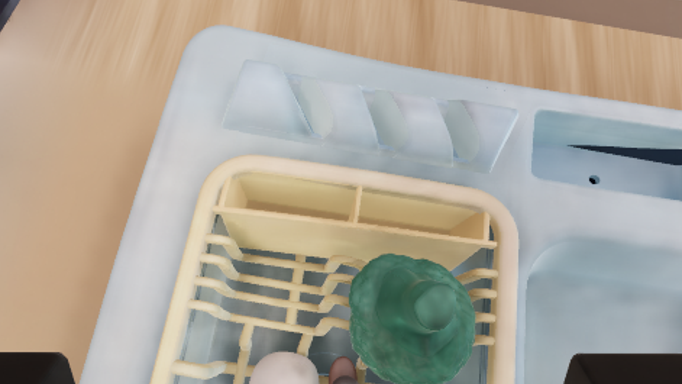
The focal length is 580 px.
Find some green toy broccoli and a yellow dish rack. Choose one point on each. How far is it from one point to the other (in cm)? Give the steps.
Green toy broccoli: at (398, 297), depth ≈ 20.4 cm
Yellow dish rack: at (330, 200), depth ≈ 25.9 cm
Offset in the image plane ≈ 3.6 cm
Depth offset = 25.9 − 20.4 = 5.5 cm
Distance = √(offset in the image plane² + depth offset²) = √(3.6² + 5.5²) = 6.6 cm
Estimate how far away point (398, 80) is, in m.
0.267
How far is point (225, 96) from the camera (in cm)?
25.7
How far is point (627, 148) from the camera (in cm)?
29.4
